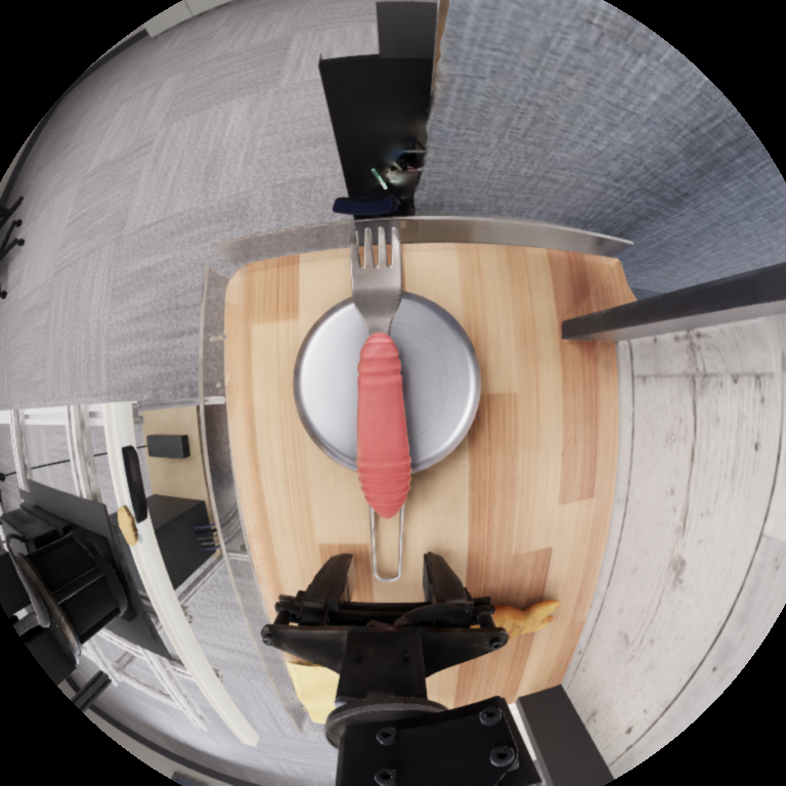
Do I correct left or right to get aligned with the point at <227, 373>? Left.
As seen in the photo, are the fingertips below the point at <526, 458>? Yep.
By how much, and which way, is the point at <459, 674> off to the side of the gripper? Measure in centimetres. Right 5.7cm.
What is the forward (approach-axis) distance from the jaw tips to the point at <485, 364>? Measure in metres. 0.011m.
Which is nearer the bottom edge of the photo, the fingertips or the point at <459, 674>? The point at <459, 674>.
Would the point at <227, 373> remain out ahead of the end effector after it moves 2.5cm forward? Nope.
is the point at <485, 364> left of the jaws Nope.
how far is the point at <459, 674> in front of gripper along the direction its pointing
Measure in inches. 0.5in.
